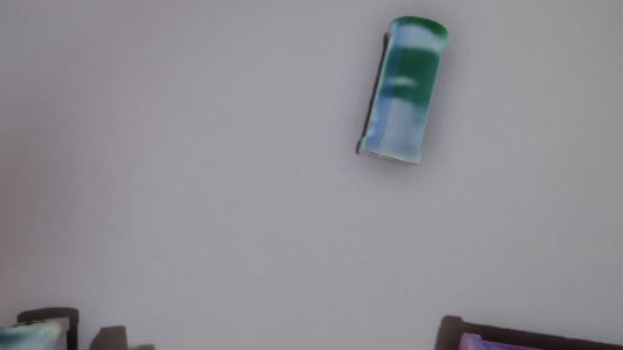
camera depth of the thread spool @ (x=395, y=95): 11.5 centimeters.
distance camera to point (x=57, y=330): 12.8 centimeters.
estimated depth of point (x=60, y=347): 12.9 centimeters.
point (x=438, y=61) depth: 11.9 centimeters.
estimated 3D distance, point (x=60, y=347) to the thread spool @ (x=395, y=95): 10.6 centimeters.
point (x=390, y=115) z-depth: 11.5 centimeters.
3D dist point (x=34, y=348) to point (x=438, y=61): 12.2 centimeters.
